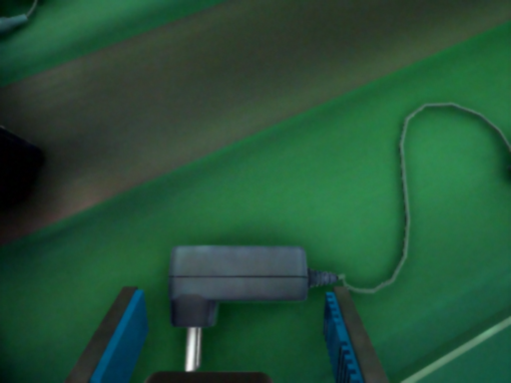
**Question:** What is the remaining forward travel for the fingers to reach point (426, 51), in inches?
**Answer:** About 5.0 in.

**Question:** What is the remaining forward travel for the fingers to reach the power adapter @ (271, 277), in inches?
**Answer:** About 0.3 in.

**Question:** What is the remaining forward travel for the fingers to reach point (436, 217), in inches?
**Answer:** About 2.3 in.

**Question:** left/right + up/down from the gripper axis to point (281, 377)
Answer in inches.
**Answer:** Right by 0.8 in, then down by 1.8 in.

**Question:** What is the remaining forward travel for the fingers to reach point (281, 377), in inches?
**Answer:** About 0.4 in.

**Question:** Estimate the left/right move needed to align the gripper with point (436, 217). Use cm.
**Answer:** Right by 10.9 cm.

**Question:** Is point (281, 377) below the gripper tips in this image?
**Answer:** Yes.

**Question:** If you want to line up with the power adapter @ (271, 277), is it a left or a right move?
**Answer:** Right.

